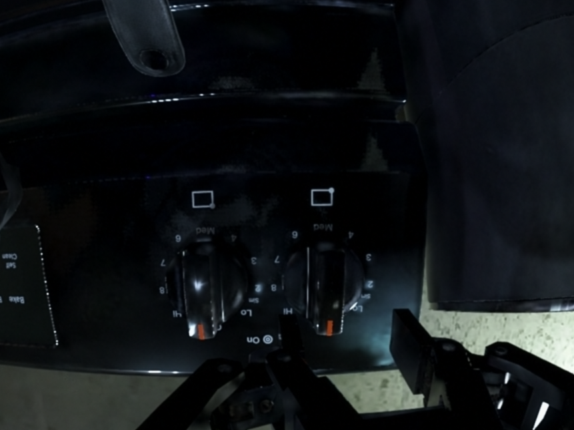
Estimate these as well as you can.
Operator: Which sits further from the lens, point 271,367 or point 291,245?
Robot: point 291,245
Operator: Which sits further from the lens, point 563,50 or point 221,20?
Robot: point 221,20
Operator: Checking: how far is point 241,134 from my camera right now, in centimetres? Leave out the unit.
Robot: 24.9
Operator: What's the z-distance of point 48,177 from the camera, in centimetres? Leave out the unit.
Robot: 23.3
Operator: What's the distance to point 388,144 from the camera position, in centimetres? Leave out the unit.
Robot: 25.0
Operator: Give the 3D distance separating point 563,50 and point 291,245. Measure in centimetres. Leave out the unit.
Robot: 18.8
